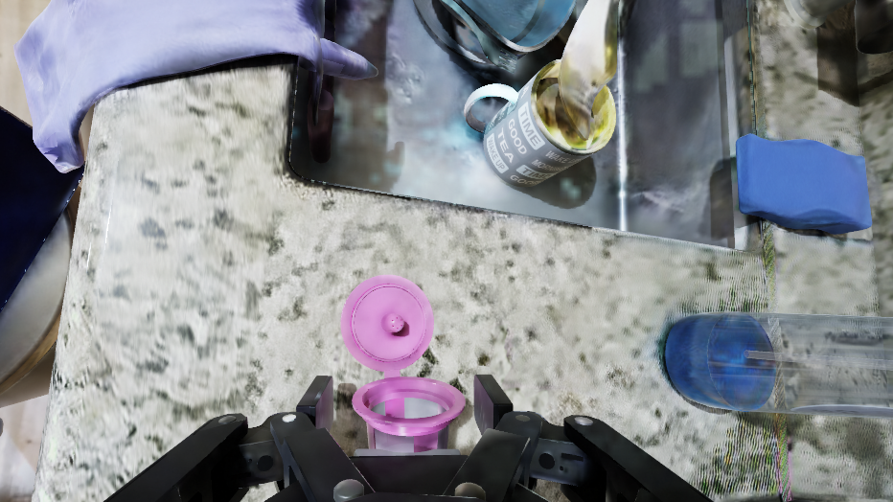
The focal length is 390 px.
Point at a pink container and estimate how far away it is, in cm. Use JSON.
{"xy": [401, 324], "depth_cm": 19.3}
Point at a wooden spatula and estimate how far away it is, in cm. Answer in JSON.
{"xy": [594, 53], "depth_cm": 30.7}
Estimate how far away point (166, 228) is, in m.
0.182
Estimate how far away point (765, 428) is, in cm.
28.6
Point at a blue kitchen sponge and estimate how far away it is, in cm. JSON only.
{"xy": [767, 191], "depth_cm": 29.6}
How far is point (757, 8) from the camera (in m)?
0.335
